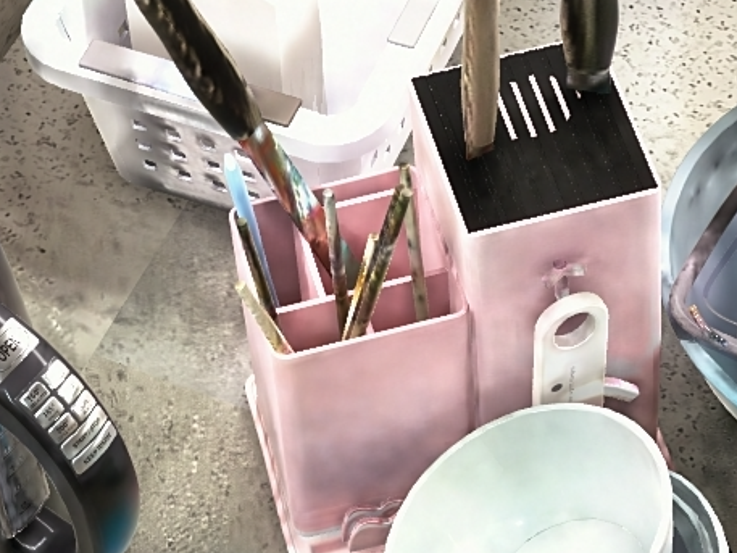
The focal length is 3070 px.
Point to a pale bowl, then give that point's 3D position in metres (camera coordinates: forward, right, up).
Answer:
(557,523), at (1.535, 0.094, -0.123)

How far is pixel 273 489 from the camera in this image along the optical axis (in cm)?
161.7

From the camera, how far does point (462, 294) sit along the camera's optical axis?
148.8 cm

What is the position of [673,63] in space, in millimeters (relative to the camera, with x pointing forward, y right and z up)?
(1794, 178, 125)

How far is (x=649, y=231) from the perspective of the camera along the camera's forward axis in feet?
4.817

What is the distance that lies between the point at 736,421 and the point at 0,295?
0.421m

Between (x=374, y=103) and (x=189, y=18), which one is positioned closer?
(x=189, y=18)

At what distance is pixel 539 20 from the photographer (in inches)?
71.64

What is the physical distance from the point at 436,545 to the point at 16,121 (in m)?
0.426

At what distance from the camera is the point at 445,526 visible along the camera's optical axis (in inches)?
60.12

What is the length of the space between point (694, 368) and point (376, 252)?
0.276 metres

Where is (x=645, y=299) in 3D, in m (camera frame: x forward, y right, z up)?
(1.512, 0.137, -0.011)

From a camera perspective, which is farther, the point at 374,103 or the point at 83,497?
the point at 374,103

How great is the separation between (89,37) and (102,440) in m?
0.345

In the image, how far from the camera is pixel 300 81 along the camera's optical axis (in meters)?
1.713

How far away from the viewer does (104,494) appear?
1.445 m

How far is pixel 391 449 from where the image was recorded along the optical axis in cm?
155.4

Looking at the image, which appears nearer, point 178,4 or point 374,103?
point 178,4

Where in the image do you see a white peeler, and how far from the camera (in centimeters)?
(565, 363), 150.7 centimeters
